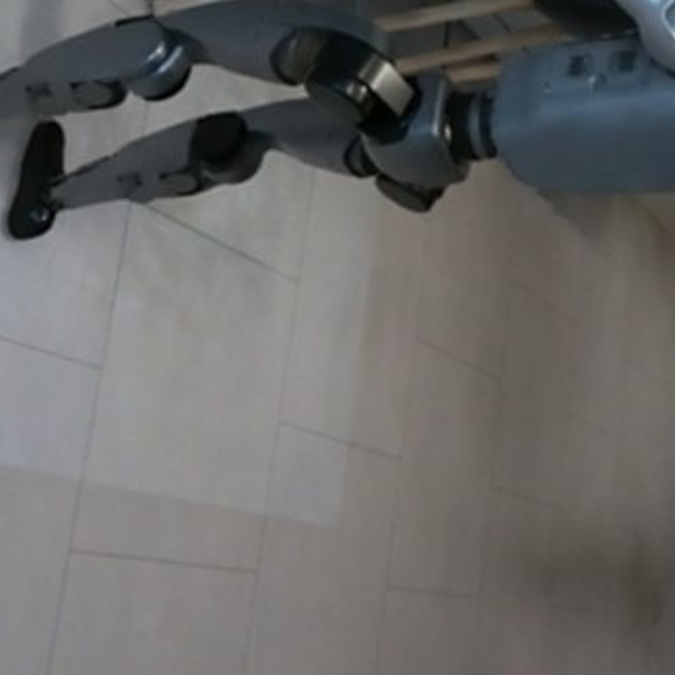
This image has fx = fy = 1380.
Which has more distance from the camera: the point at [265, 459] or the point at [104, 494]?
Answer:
Between the point at [104, 494] and the point at [265, 459], the greater distance from the camera belongs to the point at [265, 459].
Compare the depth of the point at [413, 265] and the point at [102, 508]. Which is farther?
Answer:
Of the point at [413, 265] and the point at [102, 508], the more remote from the camera is the point at [413, 265].
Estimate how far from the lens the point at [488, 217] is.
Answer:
Relative to the camera, the point at [488, 217] sits at a depth of 12.5 ft.
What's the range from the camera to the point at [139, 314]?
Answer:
The range from the camera to the point at [139, 314] is 7.9 ft.
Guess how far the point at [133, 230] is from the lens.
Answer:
The z-distance from the camera to the point at [133, 230] is 7.8 ft.
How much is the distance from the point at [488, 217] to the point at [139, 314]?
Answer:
The distance from the point at [488, 217] to the point at [139, 314] is 5.3 ft.
